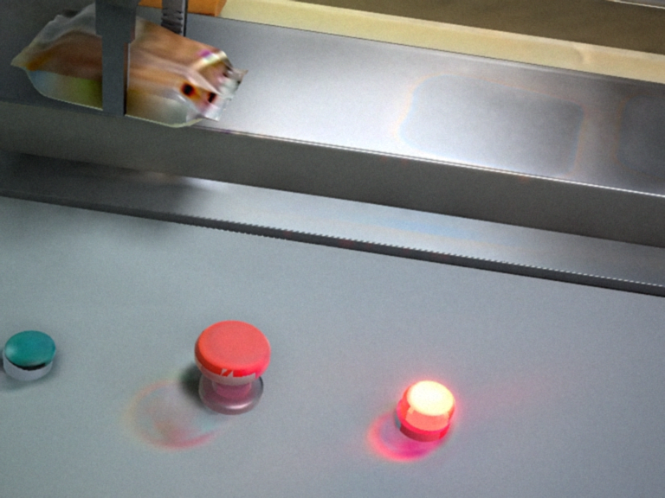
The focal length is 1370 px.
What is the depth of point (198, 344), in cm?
67.5
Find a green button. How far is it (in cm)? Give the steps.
Position in the image: (30, 343)
Endpoints: (4, 350), (55, 350)
Size in the image = 55 - 4 = 51 px
True size ~ 2.5 cm
Distance from the camera = focal length * true size / size in the image = 1370 * 2.5 / 51 = 67.2 cm
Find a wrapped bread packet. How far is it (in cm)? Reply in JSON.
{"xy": [165, 69], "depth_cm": 71.6}
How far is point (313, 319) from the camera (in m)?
0.74
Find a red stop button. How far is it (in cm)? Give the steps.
Position in the image: (238, 347)
Endpoints: (193, 353), (271, 353)
Size in the image = 271 - 193 = 78 px
True size ~ 3.8 cm
Distance from the camera = focal length * true size / size in the image = 1370 * 3.8 / 78 = 66.7 cm
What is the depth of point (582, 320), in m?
0.76
